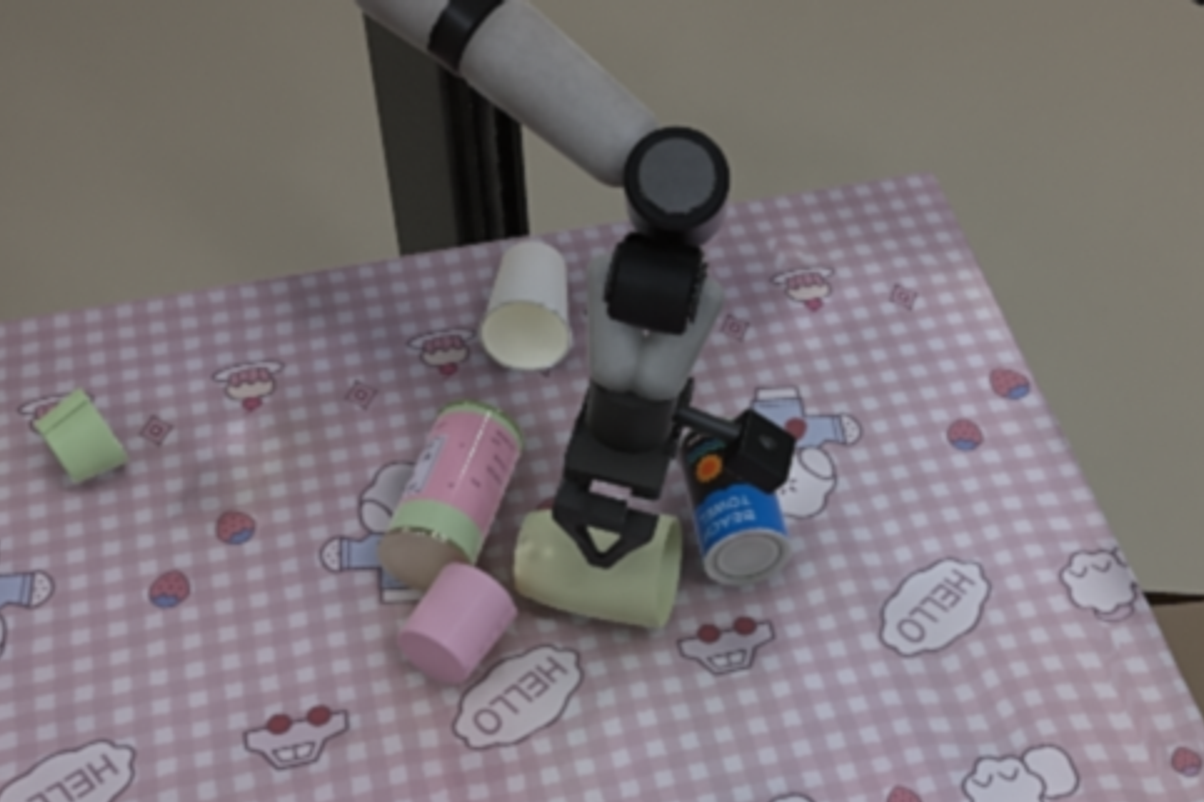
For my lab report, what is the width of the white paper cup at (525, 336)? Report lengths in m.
around 0.06 m
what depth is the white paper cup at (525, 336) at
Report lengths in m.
around 1.49 m
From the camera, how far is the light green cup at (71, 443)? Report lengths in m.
around 1.33 m
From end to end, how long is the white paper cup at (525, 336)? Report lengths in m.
around 0.11 m
